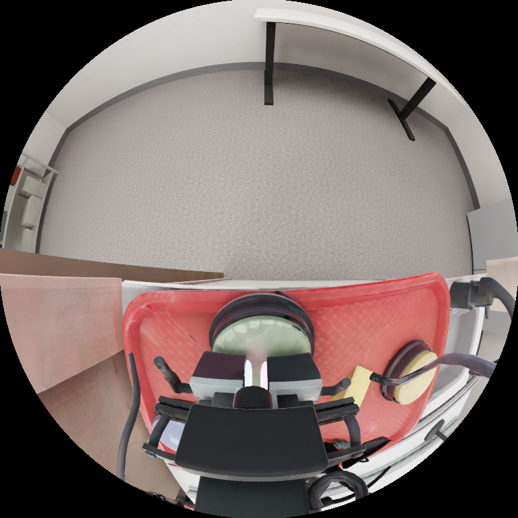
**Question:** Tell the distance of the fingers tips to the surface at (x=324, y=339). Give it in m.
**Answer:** approx 0.08 metres

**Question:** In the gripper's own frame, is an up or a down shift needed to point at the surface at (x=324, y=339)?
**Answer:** Move the gripper down.

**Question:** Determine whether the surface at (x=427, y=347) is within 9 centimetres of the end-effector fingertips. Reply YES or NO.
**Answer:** NO

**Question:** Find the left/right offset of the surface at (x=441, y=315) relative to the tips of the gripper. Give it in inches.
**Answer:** Looks like 10 inches to the right.

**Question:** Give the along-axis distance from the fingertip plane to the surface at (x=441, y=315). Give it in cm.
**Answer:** Roughly 4 centimetres.

